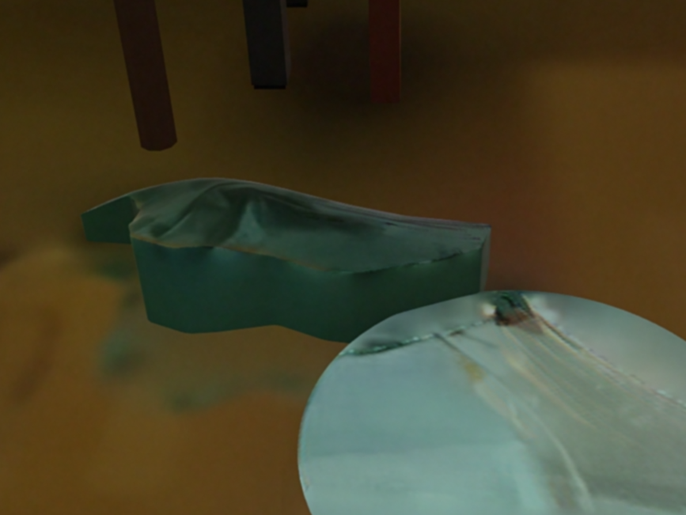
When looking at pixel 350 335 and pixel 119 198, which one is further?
pixel 119 198

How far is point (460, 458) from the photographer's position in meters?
0.82

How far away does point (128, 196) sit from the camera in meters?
1.09

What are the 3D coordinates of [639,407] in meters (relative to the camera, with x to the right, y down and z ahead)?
(0.255, 0.129, 0.858)

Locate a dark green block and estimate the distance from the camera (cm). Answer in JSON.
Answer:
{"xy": [185, 271], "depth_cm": 95.7}

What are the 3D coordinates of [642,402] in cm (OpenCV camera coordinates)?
(25.8, 12.5, 86.2)

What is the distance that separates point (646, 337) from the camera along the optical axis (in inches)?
36.47

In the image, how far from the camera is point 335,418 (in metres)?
0.86

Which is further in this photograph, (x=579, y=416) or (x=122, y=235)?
(x=122, y=235)

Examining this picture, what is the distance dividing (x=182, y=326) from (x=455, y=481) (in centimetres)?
34.1

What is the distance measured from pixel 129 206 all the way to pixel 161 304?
0.15m

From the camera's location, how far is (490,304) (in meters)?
0.97

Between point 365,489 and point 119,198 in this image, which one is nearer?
point 365,489

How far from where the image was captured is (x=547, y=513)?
77.3cm

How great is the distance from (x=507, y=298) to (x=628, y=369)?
140mm

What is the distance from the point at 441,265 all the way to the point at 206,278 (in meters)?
0.23

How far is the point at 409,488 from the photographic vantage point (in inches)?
31.40

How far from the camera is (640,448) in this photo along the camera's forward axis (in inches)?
32.31
